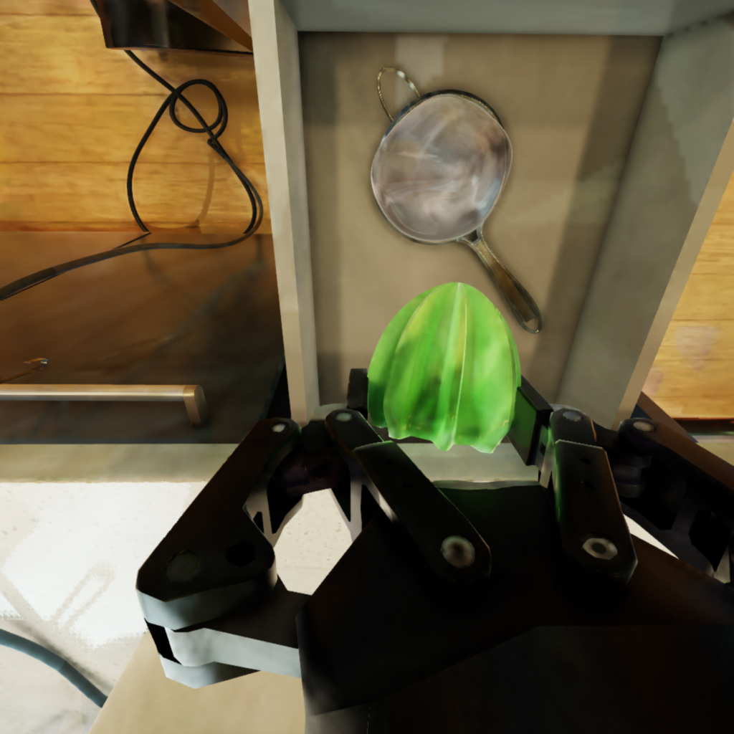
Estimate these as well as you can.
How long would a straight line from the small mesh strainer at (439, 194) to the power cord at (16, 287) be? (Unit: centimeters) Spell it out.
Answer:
thirty-eight centimetres
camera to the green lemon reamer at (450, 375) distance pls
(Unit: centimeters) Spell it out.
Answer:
twelve centimetres
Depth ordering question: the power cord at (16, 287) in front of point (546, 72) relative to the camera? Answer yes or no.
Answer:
no
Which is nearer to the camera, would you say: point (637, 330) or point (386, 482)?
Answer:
point (386, 482)
